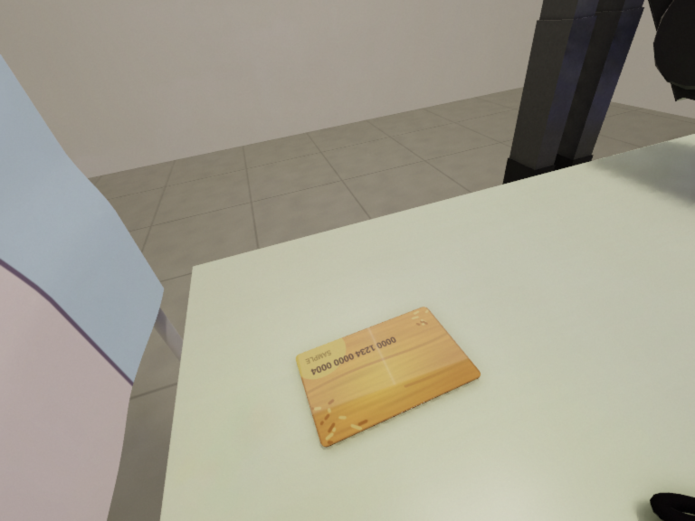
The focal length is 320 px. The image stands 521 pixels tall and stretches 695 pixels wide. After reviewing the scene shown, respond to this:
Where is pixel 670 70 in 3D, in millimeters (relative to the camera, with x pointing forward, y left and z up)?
(255, -256, 151)

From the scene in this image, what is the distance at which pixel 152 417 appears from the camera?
965mm

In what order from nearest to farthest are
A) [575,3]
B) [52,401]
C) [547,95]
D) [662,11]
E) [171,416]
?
[52,401], [662,11], [575,3], [547,95], [171,416]

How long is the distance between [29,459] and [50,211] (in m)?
0.198

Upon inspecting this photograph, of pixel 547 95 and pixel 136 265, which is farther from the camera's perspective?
pixel 547 95

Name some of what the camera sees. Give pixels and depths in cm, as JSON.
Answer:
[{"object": "wood-patterned card", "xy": [413, 353], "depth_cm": 17.9}]

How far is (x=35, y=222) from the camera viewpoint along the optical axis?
265 millimetres

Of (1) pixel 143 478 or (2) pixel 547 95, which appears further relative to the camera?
(1) pixel 143 478

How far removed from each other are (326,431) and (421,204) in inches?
67.12

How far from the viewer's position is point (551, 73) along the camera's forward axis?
559 mm

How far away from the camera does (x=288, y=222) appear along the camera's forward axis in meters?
1.770

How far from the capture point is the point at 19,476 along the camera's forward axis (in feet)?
0.607

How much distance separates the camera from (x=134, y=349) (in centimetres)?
34.5

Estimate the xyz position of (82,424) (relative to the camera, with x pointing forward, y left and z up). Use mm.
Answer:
(243, 200, -124)

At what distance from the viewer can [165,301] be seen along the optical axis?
4.502 feet

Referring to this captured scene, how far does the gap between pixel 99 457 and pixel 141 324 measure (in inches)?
5.88

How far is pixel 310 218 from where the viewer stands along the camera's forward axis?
70.11 inches

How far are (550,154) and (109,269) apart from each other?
2.465ft
